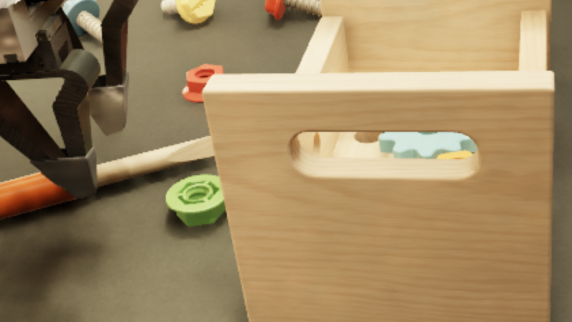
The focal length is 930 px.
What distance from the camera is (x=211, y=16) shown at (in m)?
0.72

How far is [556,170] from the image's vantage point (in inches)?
19.31

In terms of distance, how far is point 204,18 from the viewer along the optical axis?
2.348 feet

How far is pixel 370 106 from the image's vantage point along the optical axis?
12.99 inches

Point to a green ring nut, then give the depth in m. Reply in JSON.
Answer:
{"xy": [189, 196], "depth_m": 0.497}

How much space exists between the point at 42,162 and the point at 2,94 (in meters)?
0.04

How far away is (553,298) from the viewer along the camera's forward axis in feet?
1.35

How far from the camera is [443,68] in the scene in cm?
53.0

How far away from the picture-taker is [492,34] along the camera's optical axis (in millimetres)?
511

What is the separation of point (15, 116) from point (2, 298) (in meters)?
0.11

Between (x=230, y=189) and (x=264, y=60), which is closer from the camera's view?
(x=230, y=189)

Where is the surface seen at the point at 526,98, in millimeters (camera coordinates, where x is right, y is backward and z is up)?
(81, -314, 21)

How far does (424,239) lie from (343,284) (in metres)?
0.04

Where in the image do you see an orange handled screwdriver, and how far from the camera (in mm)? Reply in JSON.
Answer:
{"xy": [12, 204], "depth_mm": 510}

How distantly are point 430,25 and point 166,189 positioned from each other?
0.570 ft

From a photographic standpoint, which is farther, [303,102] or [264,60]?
[264,60]

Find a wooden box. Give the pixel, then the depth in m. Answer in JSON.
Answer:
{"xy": [356, 207], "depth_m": 0.356}

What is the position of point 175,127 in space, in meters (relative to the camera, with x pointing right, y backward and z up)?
(-0.069, -0.583, 0.021)

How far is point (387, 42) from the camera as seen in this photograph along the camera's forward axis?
1.733 feet

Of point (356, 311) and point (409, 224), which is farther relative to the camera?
point (356, 311)
